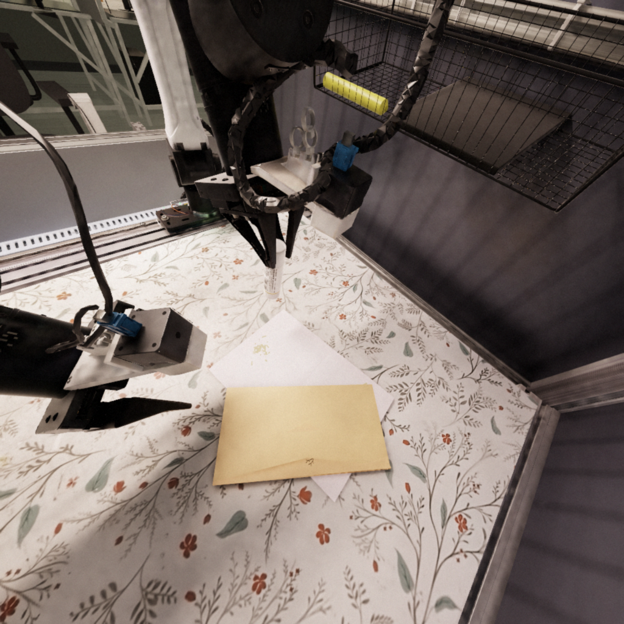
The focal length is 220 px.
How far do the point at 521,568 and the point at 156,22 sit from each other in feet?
2.657

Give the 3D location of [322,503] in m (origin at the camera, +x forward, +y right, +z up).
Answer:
(0.264, 0.013, -0.229)

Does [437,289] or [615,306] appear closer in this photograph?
[615,306]

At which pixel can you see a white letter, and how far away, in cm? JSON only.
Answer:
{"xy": [295, 345], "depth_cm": 37.5}

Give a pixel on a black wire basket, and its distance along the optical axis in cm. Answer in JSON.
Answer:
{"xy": [586, 14], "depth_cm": 21.6}

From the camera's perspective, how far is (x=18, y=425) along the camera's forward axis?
264 mm

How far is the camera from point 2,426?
261 mm

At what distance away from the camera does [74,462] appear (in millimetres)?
252

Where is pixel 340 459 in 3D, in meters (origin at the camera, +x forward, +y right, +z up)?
(0.287, 0.038, -0.191)

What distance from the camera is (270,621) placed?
20.9cm

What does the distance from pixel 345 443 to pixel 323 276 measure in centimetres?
31.5

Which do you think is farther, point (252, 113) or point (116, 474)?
point (116, 474)

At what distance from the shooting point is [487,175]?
0.753 feet

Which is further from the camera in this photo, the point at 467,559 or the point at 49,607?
the point at 467,559

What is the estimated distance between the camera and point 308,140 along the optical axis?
0.595 meters

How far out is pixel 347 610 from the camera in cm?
21.9

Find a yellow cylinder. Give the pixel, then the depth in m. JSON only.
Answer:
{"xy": [328, 76], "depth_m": 0.305}

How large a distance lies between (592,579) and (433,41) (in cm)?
47.2

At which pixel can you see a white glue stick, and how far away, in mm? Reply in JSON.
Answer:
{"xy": [272, 289], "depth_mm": 314}

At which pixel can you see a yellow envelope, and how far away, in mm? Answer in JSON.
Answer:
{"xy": [262, 439], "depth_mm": 286}

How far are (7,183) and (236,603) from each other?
90.0 cm

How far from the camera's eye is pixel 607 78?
0.490 feet
